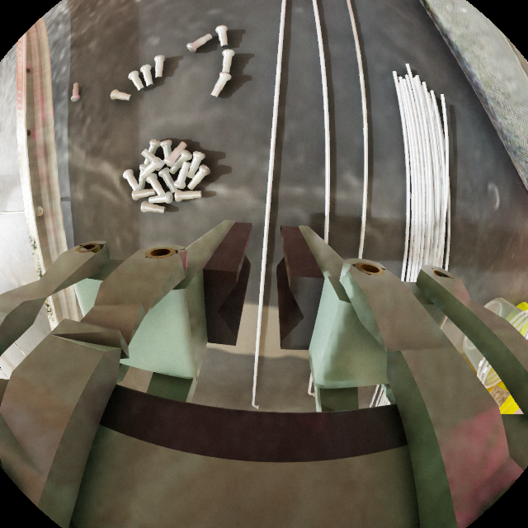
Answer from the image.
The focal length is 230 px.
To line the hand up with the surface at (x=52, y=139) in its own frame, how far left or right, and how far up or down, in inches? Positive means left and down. (5.3, -2.9)
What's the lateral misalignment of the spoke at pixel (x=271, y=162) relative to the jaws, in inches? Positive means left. -0.1
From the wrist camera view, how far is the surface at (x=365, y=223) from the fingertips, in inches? 2.3
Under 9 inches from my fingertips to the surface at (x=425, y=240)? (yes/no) yes
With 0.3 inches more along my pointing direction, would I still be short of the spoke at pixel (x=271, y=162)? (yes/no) yes
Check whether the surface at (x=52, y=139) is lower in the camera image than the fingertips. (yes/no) no
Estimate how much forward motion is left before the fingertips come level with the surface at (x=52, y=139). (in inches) 0.6
